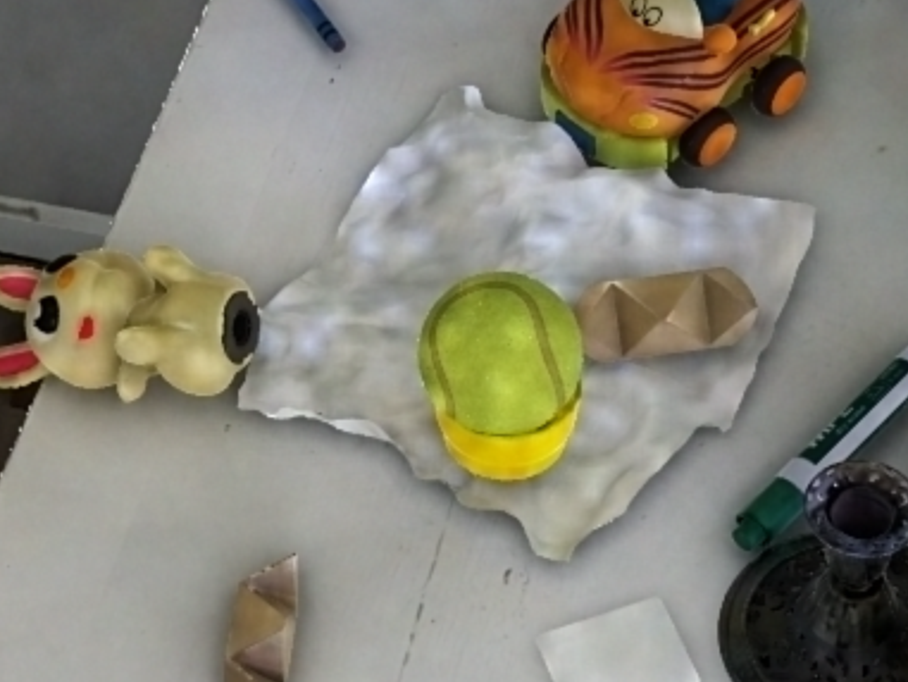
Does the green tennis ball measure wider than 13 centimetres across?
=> no
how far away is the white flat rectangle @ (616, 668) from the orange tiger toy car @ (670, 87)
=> 25.8 centimetres
